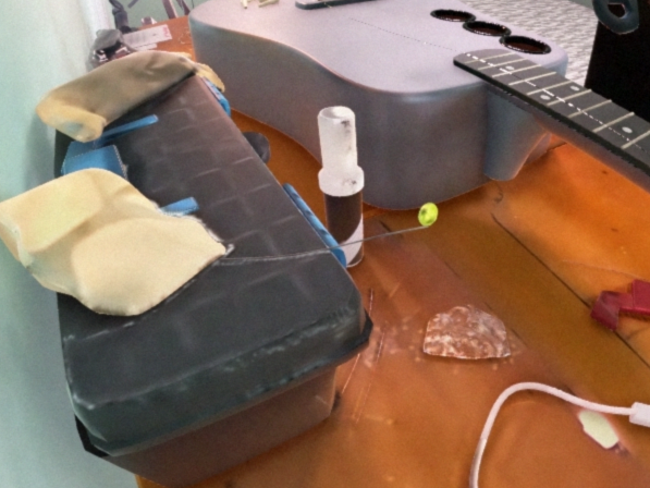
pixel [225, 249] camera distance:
17 cm
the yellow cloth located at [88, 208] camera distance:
16 cm
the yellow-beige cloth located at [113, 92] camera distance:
24 cm
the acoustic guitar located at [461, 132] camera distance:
29 cm
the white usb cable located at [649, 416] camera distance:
19 cm
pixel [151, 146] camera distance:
22 cm
